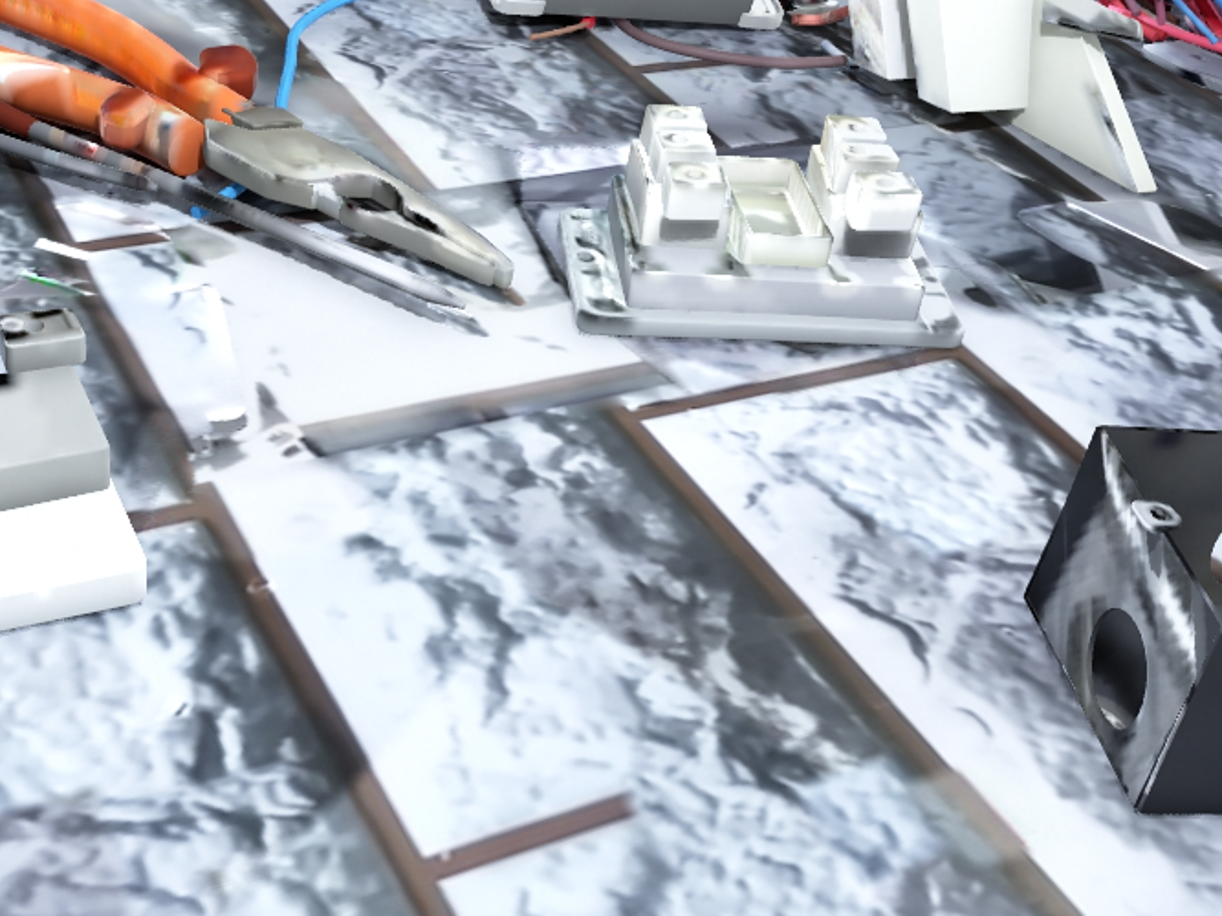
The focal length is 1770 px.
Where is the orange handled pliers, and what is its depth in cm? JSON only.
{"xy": [281, 156], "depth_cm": 43.3}
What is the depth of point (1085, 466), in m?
0.324
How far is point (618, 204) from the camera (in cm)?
42.7
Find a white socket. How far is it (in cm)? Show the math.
Position in the image: (711, 277)
Edge pixels: (559, 217), (917, 230)
Apparent size = sqrt((917 - 559)^2 + (230 - 217)^2) = 358 px
True size: about 8.8 cm
Distance = focal length * true size / apparent size = 1770 * 8.8 / 358 = 43.5 cm
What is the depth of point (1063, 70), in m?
0.503
